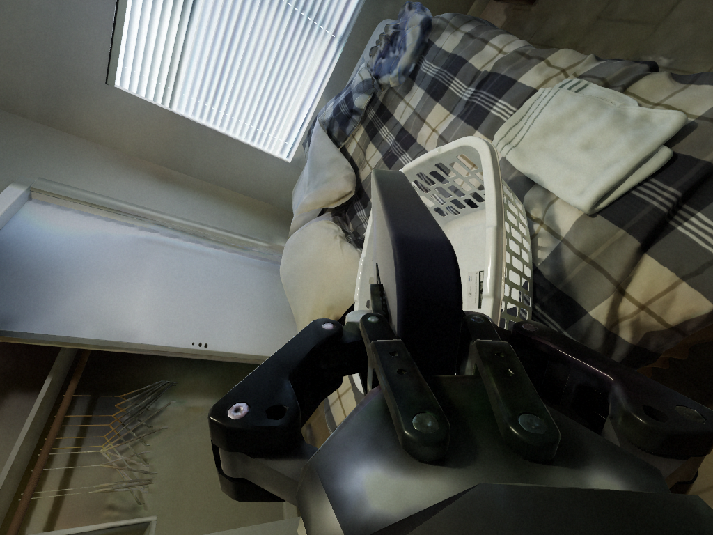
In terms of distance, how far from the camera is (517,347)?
0.121 m

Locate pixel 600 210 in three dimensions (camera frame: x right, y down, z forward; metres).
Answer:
(0.491, -0.114, 0.631)

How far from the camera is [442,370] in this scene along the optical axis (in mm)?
125

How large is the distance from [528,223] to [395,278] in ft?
2.635

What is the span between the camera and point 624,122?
24.73 inches

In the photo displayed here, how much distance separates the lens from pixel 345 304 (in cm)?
117.1

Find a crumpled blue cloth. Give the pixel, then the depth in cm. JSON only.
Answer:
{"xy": [404, 51], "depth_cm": 138.1}

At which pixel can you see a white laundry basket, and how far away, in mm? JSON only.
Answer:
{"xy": [500, 252], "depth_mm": 549}

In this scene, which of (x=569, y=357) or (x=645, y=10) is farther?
(x=645, y=10)

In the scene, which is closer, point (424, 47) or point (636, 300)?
point (636, 300)

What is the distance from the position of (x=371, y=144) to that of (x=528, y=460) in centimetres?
159.3

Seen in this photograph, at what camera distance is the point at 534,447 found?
6.9 cm

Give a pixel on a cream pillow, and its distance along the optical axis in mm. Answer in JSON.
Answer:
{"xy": [335, 184], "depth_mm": 1477}

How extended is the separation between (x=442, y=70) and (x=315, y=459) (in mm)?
1414

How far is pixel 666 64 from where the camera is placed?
119.7 cm

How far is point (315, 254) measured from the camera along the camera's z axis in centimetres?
127.0

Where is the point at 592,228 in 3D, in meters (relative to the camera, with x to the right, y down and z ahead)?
(0.476, -0.078, 0.634)

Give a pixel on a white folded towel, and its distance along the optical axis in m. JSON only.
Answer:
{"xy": [562, 148], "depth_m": 0.722}

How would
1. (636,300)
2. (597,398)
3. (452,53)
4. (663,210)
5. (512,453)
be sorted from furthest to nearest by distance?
(452,53), (636,300), (663,210), (597,398), (512,453)

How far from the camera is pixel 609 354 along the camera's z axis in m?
0.693

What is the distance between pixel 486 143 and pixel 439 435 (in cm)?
66.4
